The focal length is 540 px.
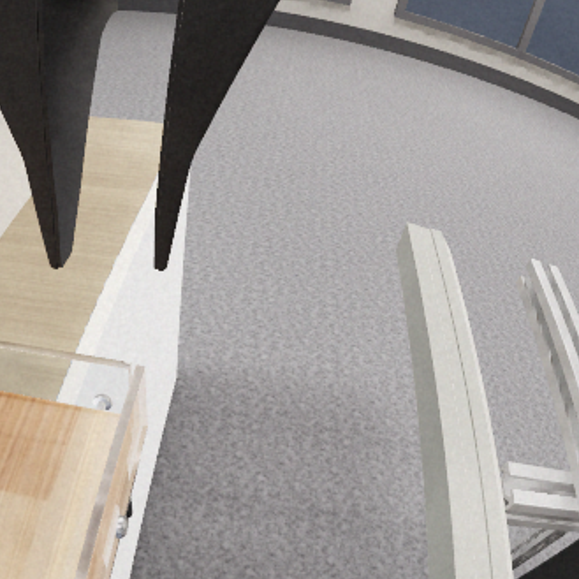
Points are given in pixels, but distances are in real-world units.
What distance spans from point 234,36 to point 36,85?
0.141ft

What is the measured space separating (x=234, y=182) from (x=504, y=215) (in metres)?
0.870

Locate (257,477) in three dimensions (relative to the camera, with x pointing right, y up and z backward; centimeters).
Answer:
(-4.9, -29.4, -80.2)

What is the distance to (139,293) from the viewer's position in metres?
0.451

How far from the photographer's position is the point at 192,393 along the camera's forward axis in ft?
2.953

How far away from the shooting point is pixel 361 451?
87.9 centimetres

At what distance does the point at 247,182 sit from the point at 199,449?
0.848 m

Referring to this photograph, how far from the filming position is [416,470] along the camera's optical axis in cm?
87.0

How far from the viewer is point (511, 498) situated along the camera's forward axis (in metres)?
0.190

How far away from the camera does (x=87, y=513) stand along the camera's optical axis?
0.135 metres

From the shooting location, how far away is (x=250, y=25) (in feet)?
0.340

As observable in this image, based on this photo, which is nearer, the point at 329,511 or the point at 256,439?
the point at 329,511

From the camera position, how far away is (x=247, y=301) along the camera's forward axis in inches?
43.26

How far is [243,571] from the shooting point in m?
0.681

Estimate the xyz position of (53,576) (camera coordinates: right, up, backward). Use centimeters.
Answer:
(-6.4, -7.5, -11.9)

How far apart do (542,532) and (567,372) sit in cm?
37.5

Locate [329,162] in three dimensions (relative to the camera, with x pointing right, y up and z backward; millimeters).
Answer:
(127, 398, -1647)

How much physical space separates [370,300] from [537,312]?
910 mm

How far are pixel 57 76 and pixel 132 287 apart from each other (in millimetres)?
319
